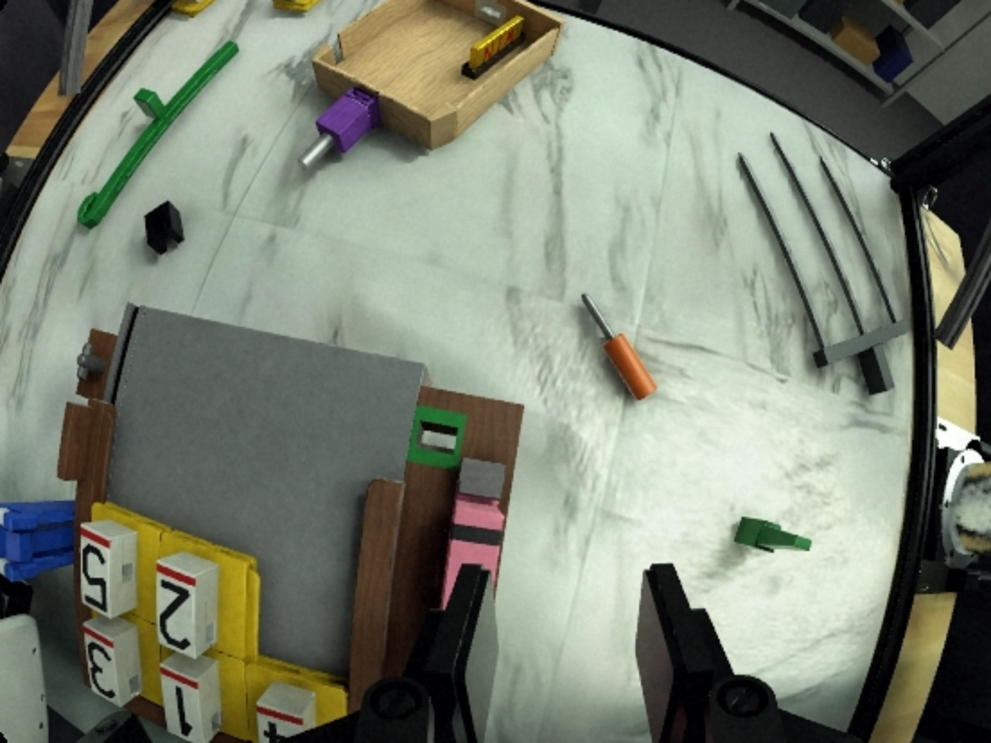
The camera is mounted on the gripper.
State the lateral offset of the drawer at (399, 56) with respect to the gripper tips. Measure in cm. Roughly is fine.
left 14 centimeters

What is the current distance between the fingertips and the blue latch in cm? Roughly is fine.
24 centimeters

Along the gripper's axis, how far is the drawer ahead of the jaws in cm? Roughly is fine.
25 centimeters

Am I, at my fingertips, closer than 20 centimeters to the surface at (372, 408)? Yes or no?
yes

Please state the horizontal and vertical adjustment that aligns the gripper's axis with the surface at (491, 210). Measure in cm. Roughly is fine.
left 5 centimeters, up 14 centimeters

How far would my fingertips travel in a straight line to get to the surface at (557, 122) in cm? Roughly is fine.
34 centimeters

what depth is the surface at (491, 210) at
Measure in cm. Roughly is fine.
30 centimeters

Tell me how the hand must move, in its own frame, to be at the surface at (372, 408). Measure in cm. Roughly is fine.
left 8 centimeters, up 3 centimeters, forward 8 centimeters

